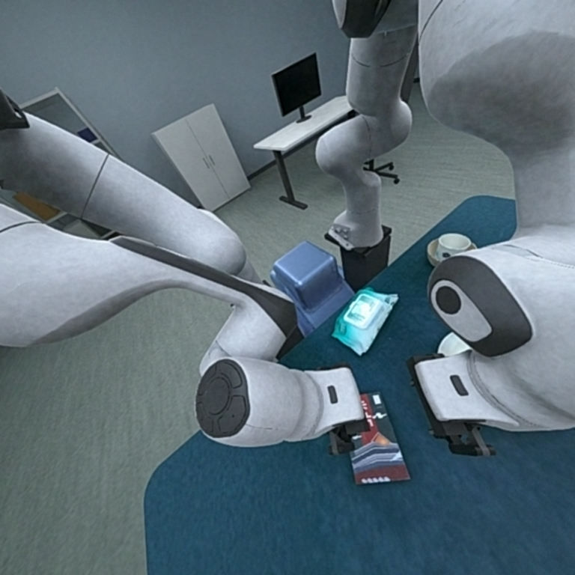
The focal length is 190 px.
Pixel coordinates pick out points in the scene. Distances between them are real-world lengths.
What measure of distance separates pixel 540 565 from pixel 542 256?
0.45 metres

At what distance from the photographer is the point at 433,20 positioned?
167 mm

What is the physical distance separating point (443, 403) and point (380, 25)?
1.527 ft

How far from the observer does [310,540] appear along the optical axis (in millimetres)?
355

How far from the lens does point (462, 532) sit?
0.31m

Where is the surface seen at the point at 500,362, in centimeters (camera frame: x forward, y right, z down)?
(19.2, 21.1, 7.5)

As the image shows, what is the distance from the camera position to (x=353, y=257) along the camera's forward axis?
31.99 inches

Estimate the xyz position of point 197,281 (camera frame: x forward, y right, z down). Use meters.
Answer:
(0.228, -0.106, -0.007)

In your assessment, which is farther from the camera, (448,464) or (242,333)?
(448,464)

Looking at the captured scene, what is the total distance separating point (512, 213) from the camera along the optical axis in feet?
2.13

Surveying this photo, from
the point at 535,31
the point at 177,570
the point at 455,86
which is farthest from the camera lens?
the point at 177,570

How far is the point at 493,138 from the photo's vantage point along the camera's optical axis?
0.685 ft

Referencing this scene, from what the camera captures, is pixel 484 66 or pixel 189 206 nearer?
pixel 484 66

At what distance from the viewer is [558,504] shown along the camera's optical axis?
0.30 m

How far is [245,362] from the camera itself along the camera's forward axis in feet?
0.67

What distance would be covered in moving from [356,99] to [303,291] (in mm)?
532

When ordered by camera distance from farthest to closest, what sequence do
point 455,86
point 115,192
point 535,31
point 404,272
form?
point 404,272
point 115,192
point 455,86
point 535,31

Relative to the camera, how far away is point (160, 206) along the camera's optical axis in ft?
1.07

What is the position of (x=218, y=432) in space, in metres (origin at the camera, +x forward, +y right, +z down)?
(0.177, -0.062, 0.132)

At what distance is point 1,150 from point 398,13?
18.43 inches

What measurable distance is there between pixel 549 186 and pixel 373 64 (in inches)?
13.39

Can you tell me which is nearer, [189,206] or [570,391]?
[570,391]

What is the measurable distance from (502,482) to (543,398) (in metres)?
0.33
